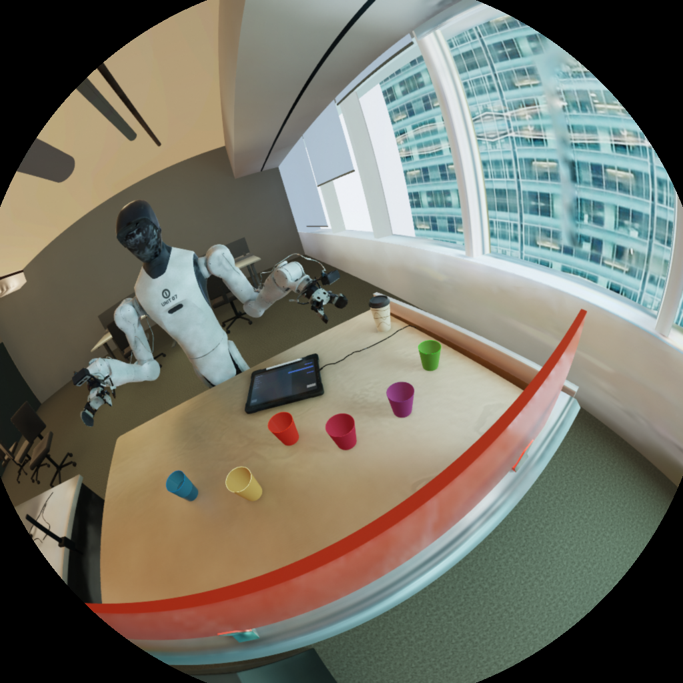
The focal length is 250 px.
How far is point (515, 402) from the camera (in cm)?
21.0
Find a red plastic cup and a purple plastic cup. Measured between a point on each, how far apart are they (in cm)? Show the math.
Red plastic cup: pixel (281, 423), depth ≈ 74.0 cm
Purple plastic cup: pixel (397, 399), depth ≈ 74.2 cm
Difference across the image ≈ 36.1 cm
Depth difference = 74.2 − 74.0 = 0.2 cm
Total distance = √(difference across the image² + depth difference²) = √(36.1² + 0.2²) = 36.1 cm
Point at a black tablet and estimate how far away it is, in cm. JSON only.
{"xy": [262, 391], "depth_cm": 93.9}
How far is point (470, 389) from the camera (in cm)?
71.8
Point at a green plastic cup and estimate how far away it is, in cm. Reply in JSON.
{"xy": [432, 355], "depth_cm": 78.5}
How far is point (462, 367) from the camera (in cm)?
80.7
